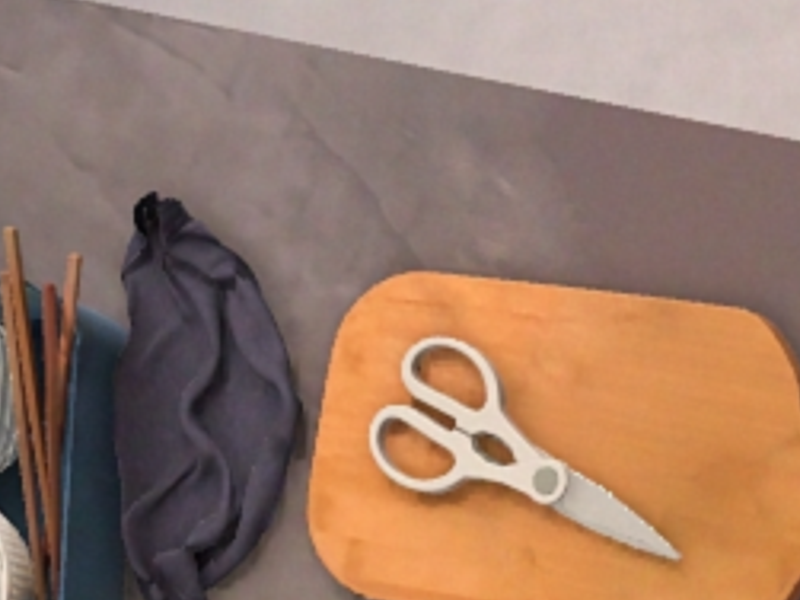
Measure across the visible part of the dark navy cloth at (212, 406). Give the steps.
Physical span: about 11.2 cm
Opposite edges: (114, 406), (302, 406)
Span in pixels = 302 - 114 = 188 px
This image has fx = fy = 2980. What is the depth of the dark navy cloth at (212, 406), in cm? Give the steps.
Depth = focal length * physical span / span in pixels = 2980 * 11.2 / 188 = 177.5 cm
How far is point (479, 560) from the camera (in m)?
1.619
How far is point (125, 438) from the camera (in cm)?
169.9
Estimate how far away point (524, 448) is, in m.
1.603
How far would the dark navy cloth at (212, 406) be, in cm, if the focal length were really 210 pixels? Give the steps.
Depth = focal length * physical span / span in pixels = 210 * 11.2 / 188 = 12.5 cm
